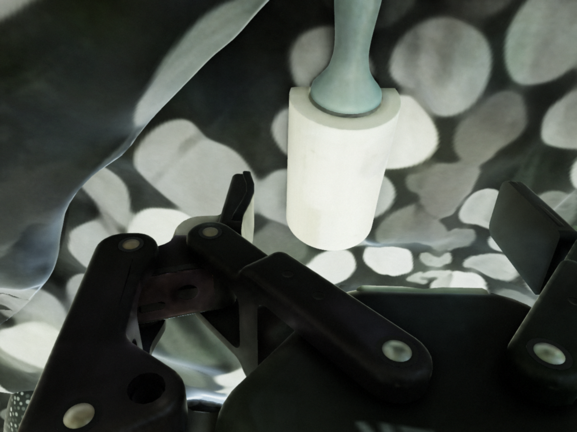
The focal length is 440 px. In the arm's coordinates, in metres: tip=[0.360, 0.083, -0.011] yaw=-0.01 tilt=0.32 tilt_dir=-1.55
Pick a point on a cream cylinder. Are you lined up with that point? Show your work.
Cream cylinder: pixel (324, 213)
Going straight down, the gripper lands at: (348, 74)
Gap right in the picture ≈ -0.005 m
Gap up in the picture ≈ -0.083 m
Picture right, in the arm's axes = (cos(yaw), sin(yaw)) = (cos(-0.01), sin(-0.01)) = (1.000, -0.010)
Picture up, in the arm's axes = (-sin(yaw), cos(yaw)) = (0.010, 1.000)
Move = gap right * picture right + gap up * picture up = -0.005 * (1.000, -0.010) + (-0.083) * (0.010, 1.000) = (-0.006, -0.083) m
New position = tip + move = (0.360, 0.083) + (-0.006, -0.083) = (0.354, 0.000) m
Distance to move = sqrt((-0.006)^2 + (-0.083)^2) = 0.083 m
Lined up (within 0.02 m)? 0.083 >= 0.02, so no
